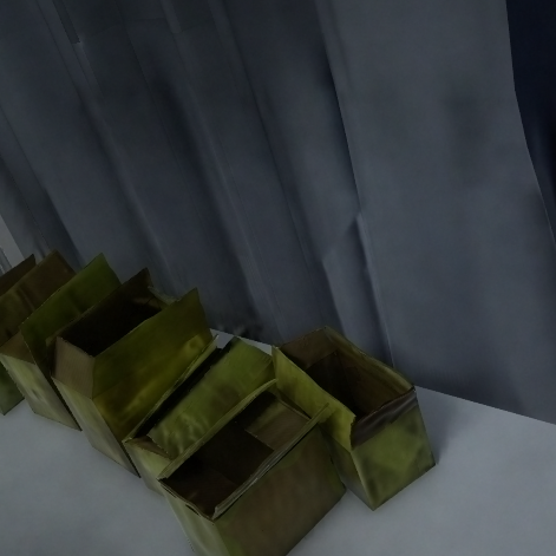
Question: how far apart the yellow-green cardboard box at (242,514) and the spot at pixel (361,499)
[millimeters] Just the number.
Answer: 144

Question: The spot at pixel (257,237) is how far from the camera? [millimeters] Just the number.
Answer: 1044

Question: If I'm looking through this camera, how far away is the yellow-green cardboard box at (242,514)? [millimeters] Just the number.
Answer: 761

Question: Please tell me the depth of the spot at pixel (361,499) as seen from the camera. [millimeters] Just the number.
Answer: 848

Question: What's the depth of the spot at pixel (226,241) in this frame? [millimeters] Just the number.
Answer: 1155

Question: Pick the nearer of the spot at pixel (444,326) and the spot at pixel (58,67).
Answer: spot at pixel (444,326)

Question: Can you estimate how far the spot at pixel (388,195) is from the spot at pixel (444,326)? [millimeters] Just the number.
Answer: 156

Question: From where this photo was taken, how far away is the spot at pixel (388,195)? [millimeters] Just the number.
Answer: 820

